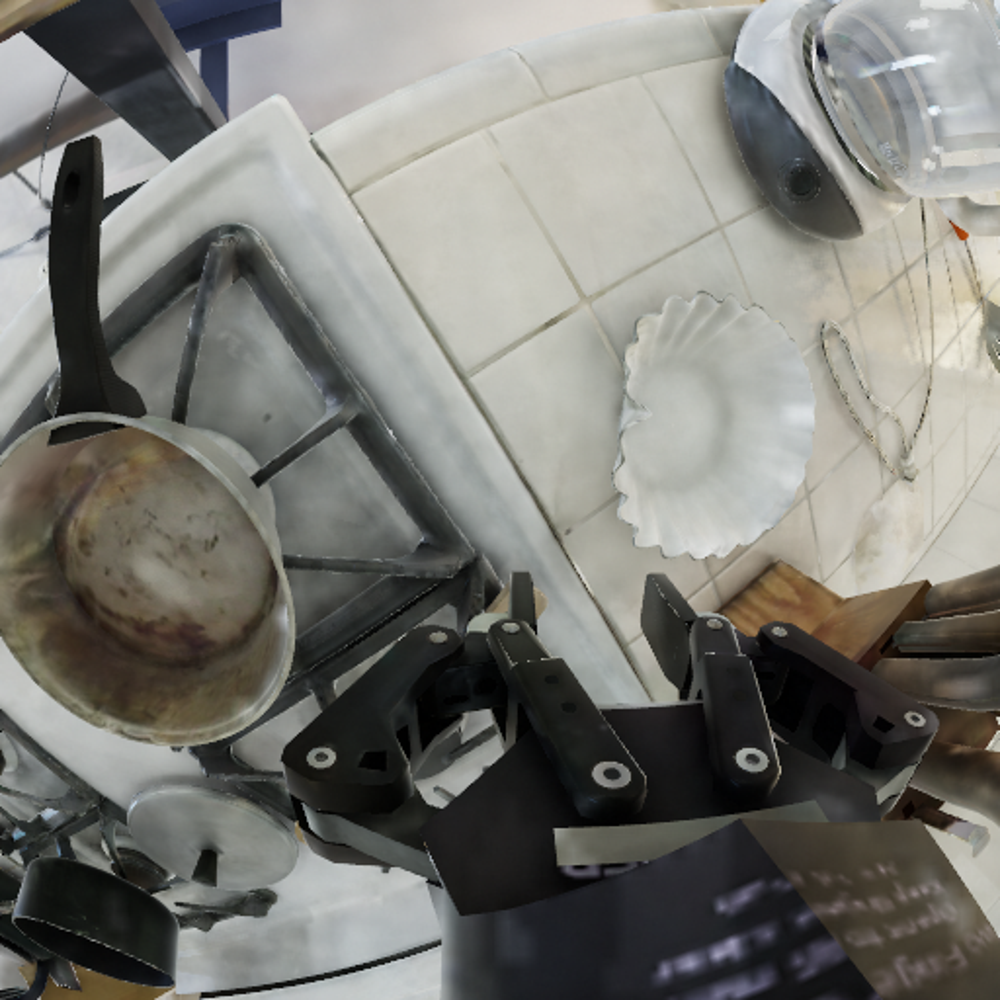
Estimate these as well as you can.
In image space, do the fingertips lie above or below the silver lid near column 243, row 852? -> above
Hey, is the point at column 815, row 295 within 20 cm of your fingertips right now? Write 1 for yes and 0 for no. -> 0
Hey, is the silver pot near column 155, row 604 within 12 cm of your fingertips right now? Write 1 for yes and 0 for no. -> 0
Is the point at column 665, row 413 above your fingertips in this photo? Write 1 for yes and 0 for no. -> 1
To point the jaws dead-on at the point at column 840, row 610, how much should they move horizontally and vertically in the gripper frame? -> right by 20.0 cm, down by 6.5 cm
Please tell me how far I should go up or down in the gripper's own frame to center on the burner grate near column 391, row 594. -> down by 4.6 cm
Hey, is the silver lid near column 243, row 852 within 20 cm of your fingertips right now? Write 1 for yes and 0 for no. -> 0
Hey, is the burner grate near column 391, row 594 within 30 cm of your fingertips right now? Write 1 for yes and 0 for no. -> 1
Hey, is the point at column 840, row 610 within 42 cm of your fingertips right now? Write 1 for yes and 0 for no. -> 1
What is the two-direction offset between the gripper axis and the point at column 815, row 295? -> right by 20.2 cm, up by 15.1 cm
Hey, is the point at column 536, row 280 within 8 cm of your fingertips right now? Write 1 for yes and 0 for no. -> 0
